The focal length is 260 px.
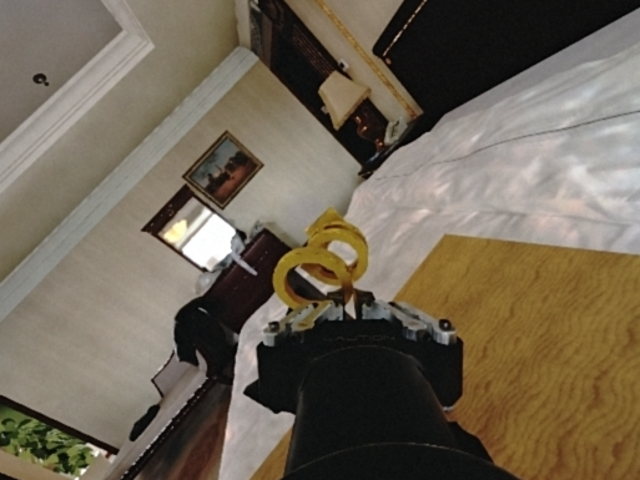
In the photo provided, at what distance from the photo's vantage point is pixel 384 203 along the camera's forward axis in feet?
3.783

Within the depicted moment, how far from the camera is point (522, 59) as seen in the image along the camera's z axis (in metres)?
1.202

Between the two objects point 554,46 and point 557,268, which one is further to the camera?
point 554,46

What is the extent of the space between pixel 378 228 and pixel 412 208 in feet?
0.648

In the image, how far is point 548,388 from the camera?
24.3 cm

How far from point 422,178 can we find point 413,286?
545 millimetres

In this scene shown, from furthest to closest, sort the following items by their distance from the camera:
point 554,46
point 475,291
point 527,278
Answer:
point 554,46
point 475,291
point 527,278

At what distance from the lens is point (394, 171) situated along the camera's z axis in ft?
4.184

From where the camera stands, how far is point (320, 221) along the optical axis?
0.322m

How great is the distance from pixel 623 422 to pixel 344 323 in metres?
0.261

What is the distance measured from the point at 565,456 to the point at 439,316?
21.4 cm

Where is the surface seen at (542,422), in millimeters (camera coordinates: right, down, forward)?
(213, 173, 231)

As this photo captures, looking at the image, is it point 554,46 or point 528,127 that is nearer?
point 528,127

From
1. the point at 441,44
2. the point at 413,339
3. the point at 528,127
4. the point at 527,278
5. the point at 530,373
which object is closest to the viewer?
the point at 413,339

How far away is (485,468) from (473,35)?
1.828 m

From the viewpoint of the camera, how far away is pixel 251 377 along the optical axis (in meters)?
1.049

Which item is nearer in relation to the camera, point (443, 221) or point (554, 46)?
point (443, 221)

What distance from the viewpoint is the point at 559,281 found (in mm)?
300

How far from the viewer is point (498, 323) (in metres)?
0.326

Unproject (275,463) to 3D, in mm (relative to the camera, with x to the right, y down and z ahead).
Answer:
(-78, 418, 487)

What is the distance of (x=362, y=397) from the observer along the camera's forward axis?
0.065 m

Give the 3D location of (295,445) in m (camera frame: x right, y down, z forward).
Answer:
(-0.005, 0.052, 0.065)

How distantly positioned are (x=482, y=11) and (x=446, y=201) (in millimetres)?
1134
